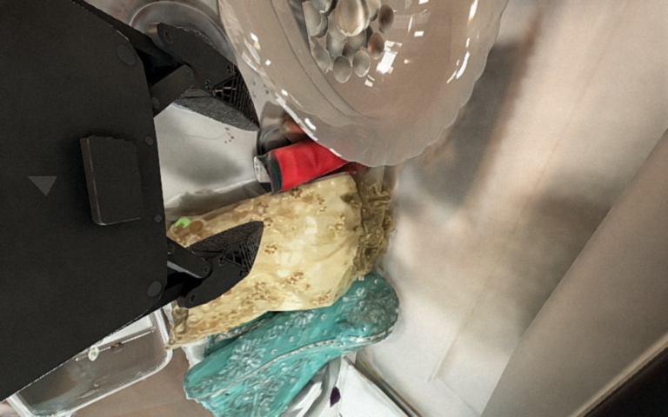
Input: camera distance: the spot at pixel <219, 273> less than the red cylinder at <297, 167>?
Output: yep
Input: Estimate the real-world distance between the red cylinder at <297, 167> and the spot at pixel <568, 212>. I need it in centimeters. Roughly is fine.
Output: Approximately 30 centimeters.
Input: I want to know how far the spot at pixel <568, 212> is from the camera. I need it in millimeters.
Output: Looks like 239 millimeters.
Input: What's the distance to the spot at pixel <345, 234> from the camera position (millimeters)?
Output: 314 millimeters.
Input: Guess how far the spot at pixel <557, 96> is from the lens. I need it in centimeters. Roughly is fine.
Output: Looks like 22 centimeters.
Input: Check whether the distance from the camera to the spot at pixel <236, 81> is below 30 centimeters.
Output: yep
